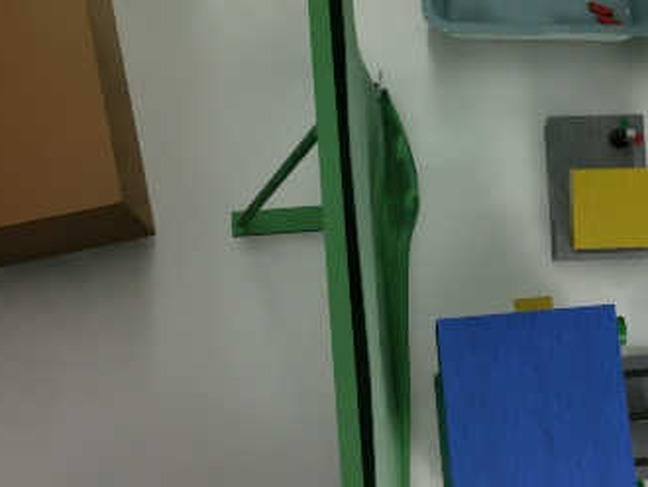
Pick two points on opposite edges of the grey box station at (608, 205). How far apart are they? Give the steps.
Real size ≈ 17.8 cm
Edges: (605, 116), (610, 258)
Apparent size = √((610 − 605)² + (258 − 116)²) = 142 px
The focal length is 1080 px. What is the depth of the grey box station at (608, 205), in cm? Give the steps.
Depth = focal length × real size ÷ apparent size = 1080 × 17.8 ÷ 142 = 135.4 cm
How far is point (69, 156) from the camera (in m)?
1.156
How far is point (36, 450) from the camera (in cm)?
125.6
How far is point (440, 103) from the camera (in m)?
1.364
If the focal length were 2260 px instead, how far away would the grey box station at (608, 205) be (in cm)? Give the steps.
Depth = focal length × real size ÷ apparent size = 2260 × 17.8 ÷ 142 = 283.3 cm
